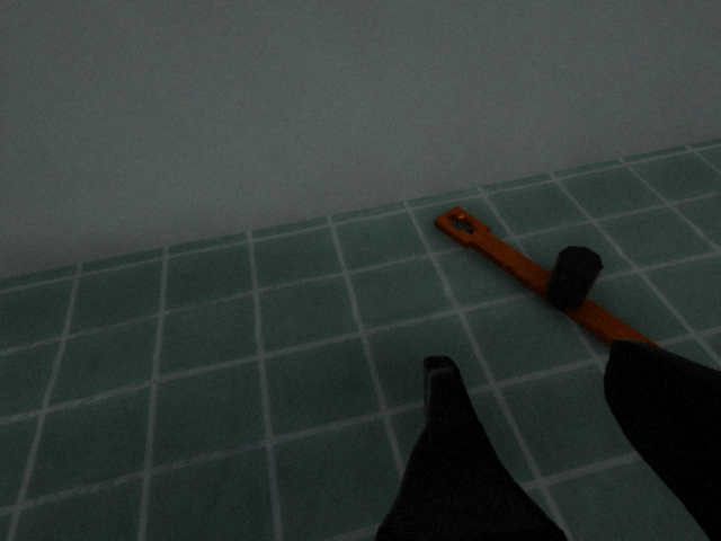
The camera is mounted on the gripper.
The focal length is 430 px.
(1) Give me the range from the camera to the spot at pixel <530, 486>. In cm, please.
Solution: Close to 15.6 centimetres.
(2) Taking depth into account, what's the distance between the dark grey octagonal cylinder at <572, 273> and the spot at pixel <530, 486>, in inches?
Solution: About 3.4 inches.
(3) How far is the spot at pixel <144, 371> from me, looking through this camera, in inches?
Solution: About 7.7 inches.
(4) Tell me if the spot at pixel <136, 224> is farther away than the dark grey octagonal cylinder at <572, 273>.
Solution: yep
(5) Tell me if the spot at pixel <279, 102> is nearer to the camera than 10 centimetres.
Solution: nope
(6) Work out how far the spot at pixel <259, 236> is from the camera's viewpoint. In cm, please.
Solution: Close to 25.1 centimetres.
